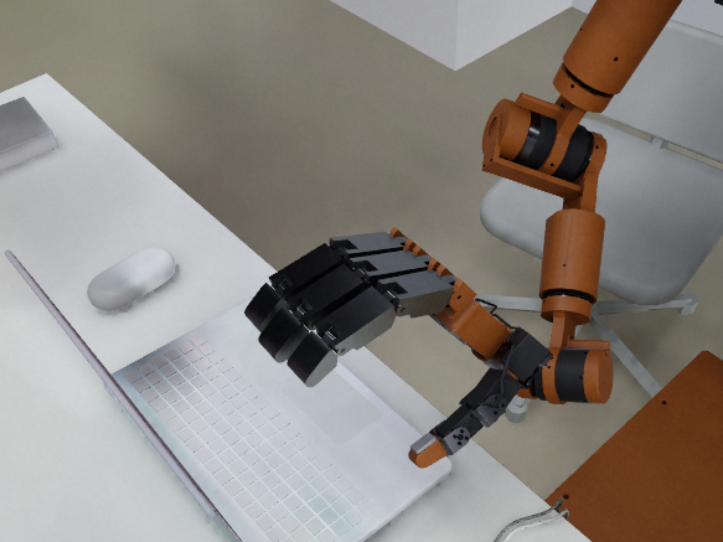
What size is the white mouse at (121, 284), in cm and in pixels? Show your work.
True span ≈ 12.6 cm
Edges: (90, 303), (172, 254)
Span in the image = √((172 − 90)² + (303 − 254)²) = 96 px
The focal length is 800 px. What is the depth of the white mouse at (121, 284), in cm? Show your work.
Depth = focal length × true span / span in the image = 800 × 12.6 / 96 = 105.0 cm
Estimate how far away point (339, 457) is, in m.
0.906
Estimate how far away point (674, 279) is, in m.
1.501
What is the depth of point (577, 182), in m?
1.030
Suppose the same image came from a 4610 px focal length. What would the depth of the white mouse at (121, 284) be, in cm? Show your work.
Depth = focal length × true span / span in the image = 4610 × 12.6 / 96 = 605.1 cm
